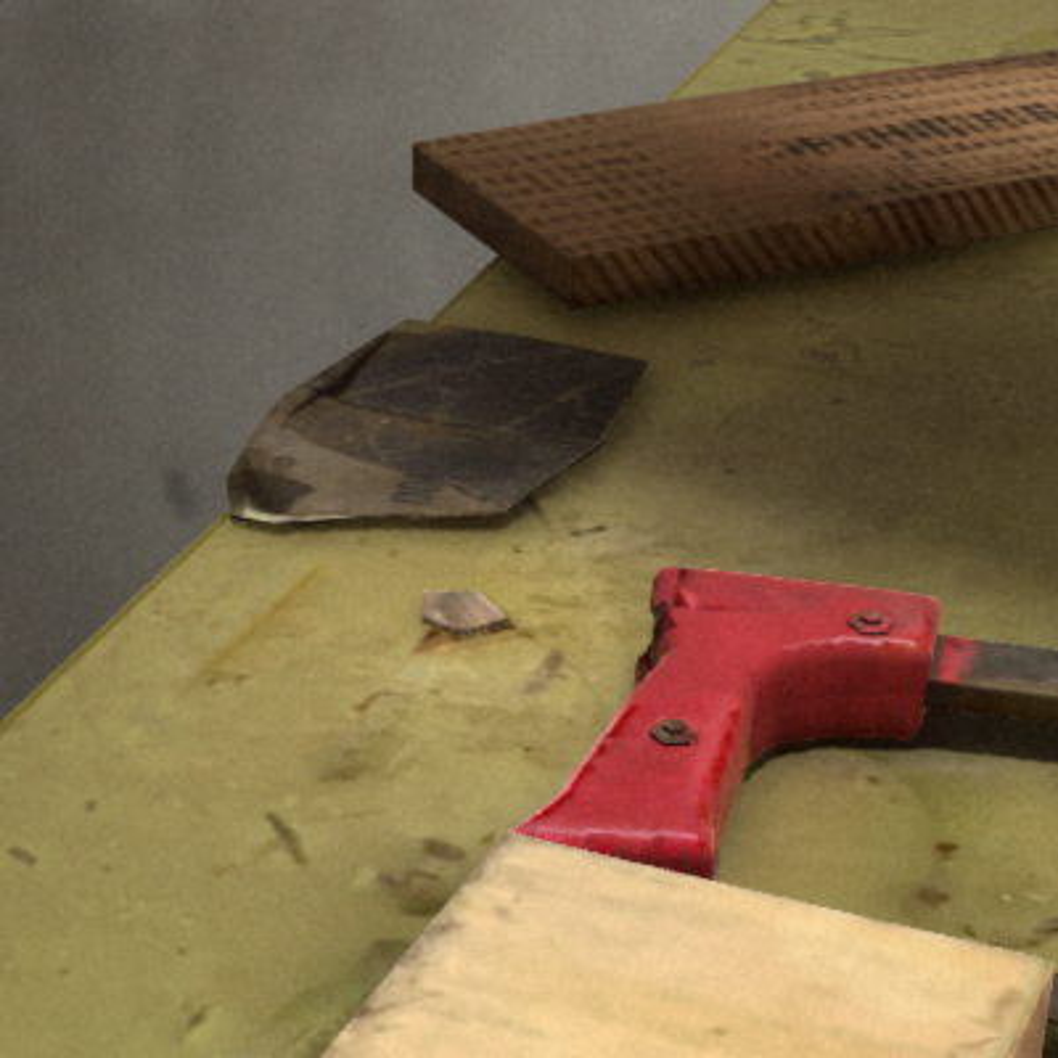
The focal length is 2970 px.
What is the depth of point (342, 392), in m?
0.71
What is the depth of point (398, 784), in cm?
56.4
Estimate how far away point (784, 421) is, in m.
0.72
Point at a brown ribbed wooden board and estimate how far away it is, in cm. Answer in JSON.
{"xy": [773, 210], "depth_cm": 79.5}
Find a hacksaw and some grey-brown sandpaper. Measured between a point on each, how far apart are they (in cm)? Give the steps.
Hacksaw: at (633, 802), depth ~ 52.0 cm
Grey-brown sandpaper: at (390, 406), depth ~ 70.5 cm
Offset in the image plane ~ 10.5 cm
Depth offset = 70.5 - 52.0 = 18.5 cm
Distance = sqrt(offset in the image plane**2 + depth offset**2) = sqrt(10.5**2 + 18.5**2) = 21.3 cm
